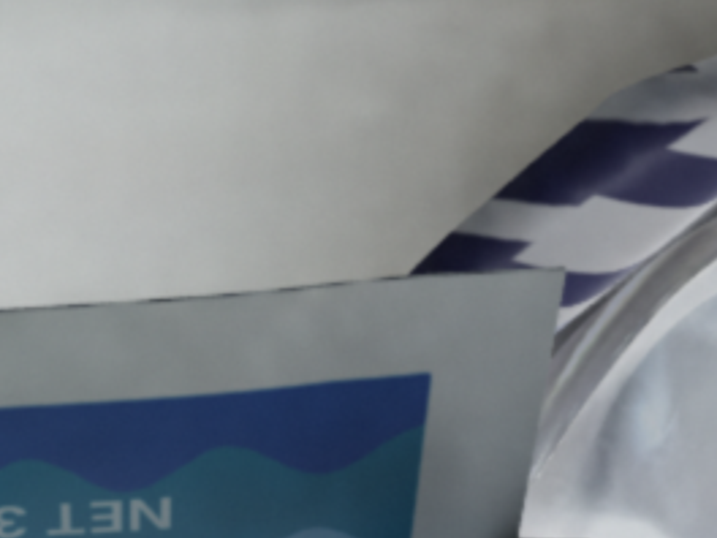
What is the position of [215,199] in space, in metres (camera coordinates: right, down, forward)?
(-0.016, -0.008, 0.158)

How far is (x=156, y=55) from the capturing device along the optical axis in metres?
0.15

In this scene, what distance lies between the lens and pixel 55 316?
61 millimetres

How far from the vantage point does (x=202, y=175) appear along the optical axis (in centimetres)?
15.6

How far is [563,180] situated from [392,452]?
0.168 feet

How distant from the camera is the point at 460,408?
0.07 meters

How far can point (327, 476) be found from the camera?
6.8 centimetres

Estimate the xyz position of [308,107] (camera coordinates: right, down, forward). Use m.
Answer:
(-0.005, -0.017, 0.154)

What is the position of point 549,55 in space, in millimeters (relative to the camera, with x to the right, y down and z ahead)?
(19, -22, 154)

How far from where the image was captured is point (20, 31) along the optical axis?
146mm

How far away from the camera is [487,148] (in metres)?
0.16

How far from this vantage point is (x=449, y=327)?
0.07 metres

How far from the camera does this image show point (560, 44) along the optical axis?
154 millimetres

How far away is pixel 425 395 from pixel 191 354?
0.01 metres

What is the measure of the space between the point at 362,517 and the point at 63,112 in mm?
93
